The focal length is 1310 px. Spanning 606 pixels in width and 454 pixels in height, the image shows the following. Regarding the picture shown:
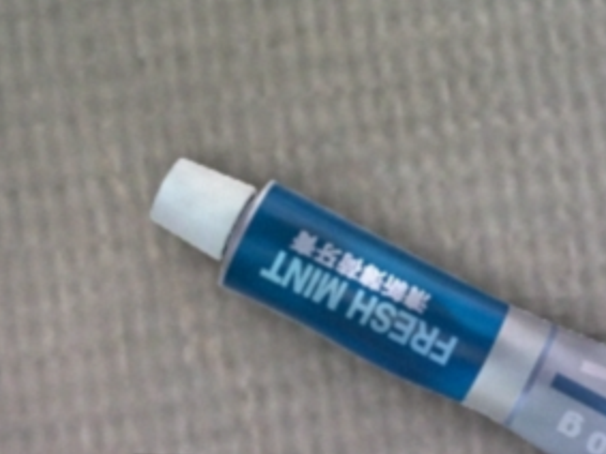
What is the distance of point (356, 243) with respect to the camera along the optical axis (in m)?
0.41

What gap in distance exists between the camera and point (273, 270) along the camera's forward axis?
407 mm

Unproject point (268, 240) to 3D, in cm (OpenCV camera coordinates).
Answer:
(-1.1, 0.4, 40.6)

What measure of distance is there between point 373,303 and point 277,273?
31mm

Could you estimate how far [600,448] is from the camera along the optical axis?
41.2 centimetres

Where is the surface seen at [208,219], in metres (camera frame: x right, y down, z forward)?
(-0.030, -0.002, 0.413)

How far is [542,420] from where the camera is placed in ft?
1.35

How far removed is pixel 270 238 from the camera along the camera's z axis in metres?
0.41

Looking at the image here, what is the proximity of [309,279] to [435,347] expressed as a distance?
0.04m

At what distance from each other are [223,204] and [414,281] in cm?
6.4

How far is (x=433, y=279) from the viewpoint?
0.41 m

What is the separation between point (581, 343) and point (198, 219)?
12.8 cm

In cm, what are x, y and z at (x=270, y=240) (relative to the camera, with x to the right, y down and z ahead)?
(-1.0, 0.4, 40.6)

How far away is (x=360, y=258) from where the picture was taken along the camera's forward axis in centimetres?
40.8

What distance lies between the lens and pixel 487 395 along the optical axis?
410 millimetres

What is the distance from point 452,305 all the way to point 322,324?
41 mm

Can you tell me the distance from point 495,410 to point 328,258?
0.07 meters

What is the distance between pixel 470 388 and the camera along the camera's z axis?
0.41 metres
